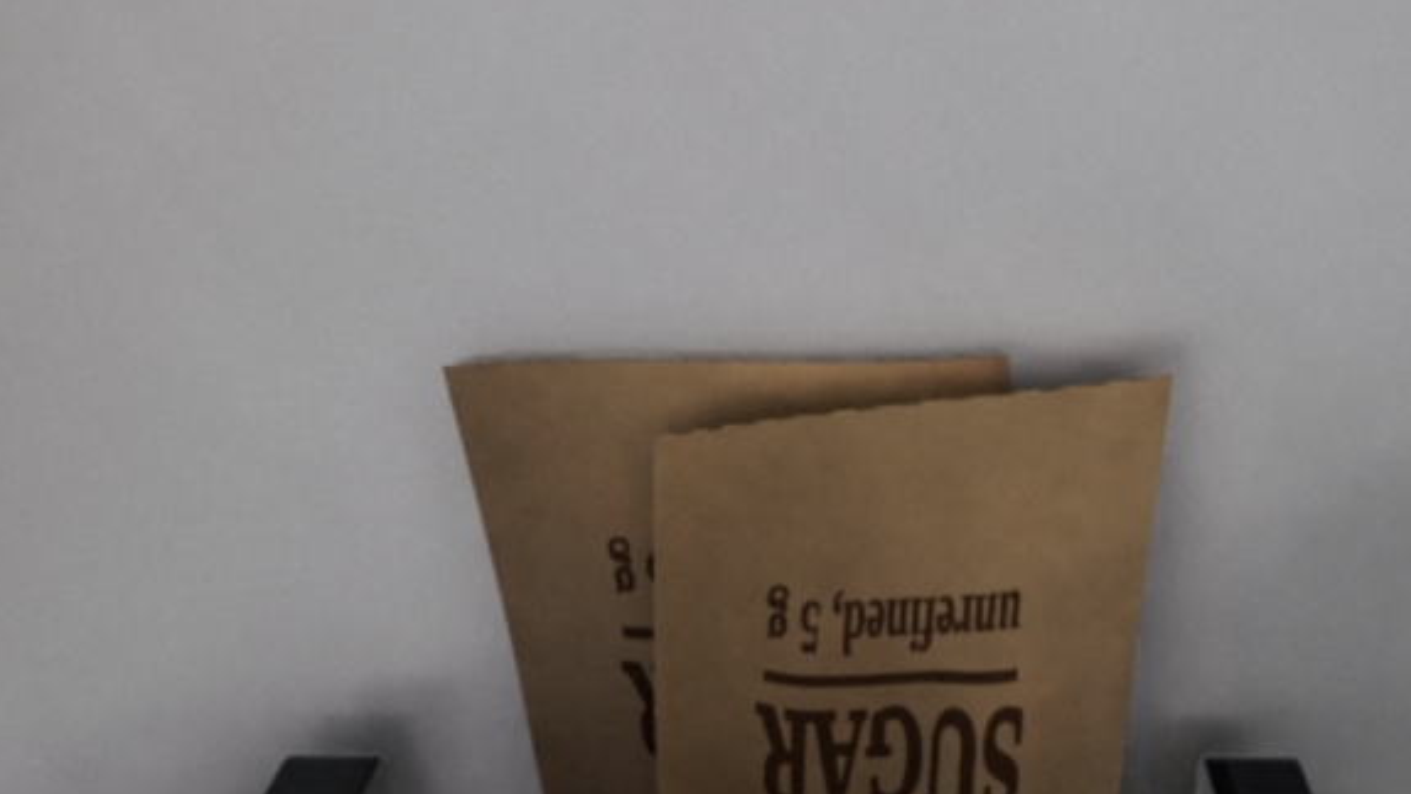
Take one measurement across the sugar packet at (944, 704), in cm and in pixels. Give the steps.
Actual span ≈ 3.3 cm
Edge pixels: (653, 704), (1128, 704)
Apparent span = 1128 - 653 = 475 px
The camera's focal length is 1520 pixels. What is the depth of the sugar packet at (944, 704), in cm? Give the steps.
Distance = focal length × actual span / apparent span = 1520 × 3.3 / 475 = 10.6 cm
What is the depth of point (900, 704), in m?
0.105
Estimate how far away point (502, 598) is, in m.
0.110
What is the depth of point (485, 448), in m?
0.106
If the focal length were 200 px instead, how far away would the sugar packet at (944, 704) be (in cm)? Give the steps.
Distance = focal length × actual span / apparent span = 200 × 3.3 / 475 = 1.4 cm
